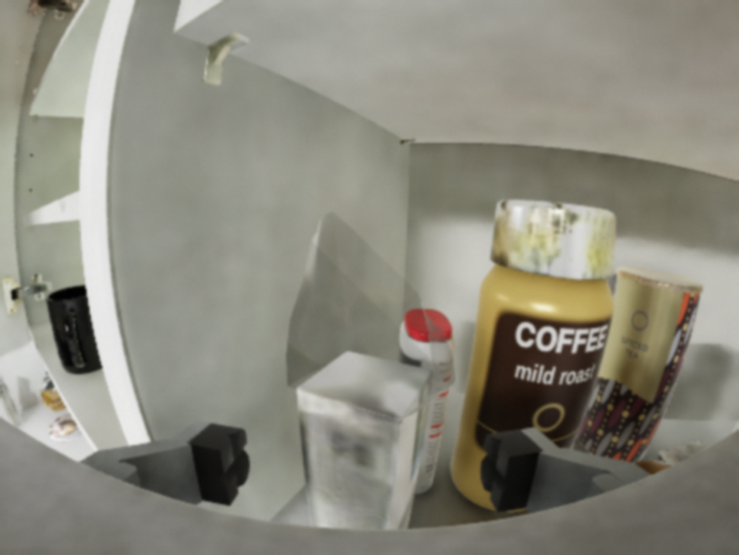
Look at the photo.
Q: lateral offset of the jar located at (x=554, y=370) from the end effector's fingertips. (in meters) 0.090 right
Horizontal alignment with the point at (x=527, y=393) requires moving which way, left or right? right
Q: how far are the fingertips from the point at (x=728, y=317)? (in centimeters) 35.7
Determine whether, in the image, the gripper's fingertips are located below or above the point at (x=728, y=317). below
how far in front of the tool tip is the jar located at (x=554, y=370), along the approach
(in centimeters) 5.3
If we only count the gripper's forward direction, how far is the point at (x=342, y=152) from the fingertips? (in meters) 0.104
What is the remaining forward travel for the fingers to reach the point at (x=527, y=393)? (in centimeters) 6.1
